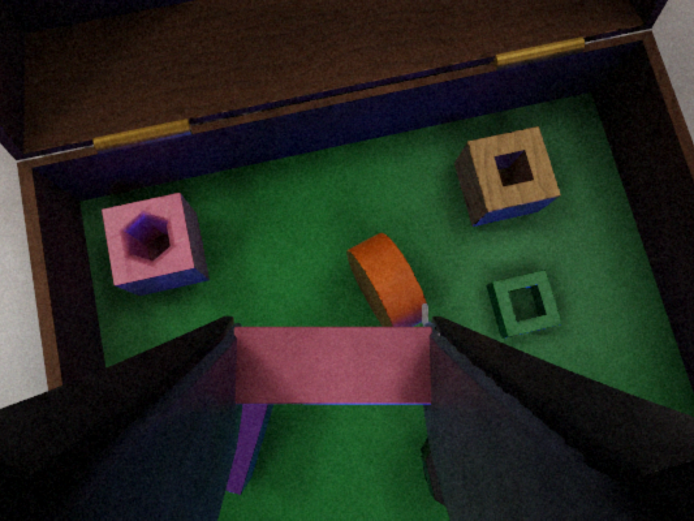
Operator: Work out how far the pink rectangular block at (345, 374) is from the camera's viewpoint.
Robot: approx. 8.5 cm
Operator: Point (138, 331) from the pink rectangular block at (345, 374), distance?
Robot: approx. 13.9 cm
Operator: Give an estimate of the distance between point (393, 158) and point (31, 5).
Robot: approx. 13.4 cm
Operator: What is the depth value of point (393, 158)?
Robot: approx. 21.8 cm
Operator: how far away is point (602, 229) from point (474, 91)
Robot: approx. 7.2 cm
Operator: How far away from the viewer does point (474, 91) sit?
Robot: approx. 19.9 cm
Operator: How far is point (225, 469) from me, looking through this camera?
Robot: approx. 7.9 cm
